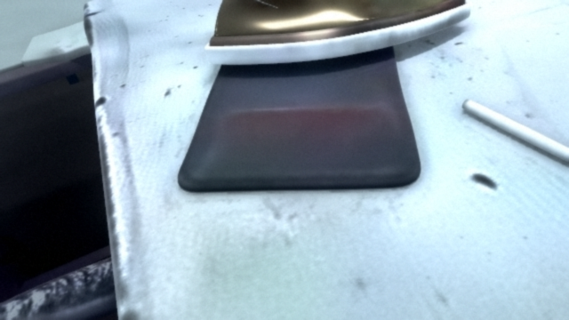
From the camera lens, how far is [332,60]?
31.6 centimetres

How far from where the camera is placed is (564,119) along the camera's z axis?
240 millimetres

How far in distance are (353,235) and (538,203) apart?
0.093 m

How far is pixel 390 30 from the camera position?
0.294m

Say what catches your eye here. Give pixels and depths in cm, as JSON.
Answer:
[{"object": "small white stick", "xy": [549, 146], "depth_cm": 21.7}]

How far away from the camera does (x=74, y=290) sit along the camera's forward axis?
867 millimetres

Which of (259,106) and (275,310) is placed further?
(259,106)

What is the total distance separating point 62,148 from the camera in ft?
5.366

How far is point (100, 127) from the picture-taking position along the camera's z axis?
0.982ft

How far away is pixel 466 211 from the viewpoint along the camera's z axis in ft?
0.657

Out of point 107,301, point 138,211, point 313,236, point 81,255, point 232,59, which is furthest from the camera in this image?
point 81,255

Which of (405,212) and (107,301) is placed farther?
(107,301)

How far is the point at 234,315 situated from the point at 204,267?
31 mm

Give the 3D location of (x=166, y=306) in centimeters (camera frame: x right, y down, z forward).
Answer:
(-5.4, 6.7, 18.3)

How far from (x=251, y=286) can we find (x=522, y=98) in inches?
8.28

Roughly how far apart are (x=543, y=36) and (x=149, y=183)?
12.30 inches

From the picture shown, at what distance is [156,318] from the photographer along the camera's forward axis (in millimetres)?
179

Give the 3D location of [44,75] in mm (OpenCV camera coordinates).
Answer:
(-382, -135, 638)
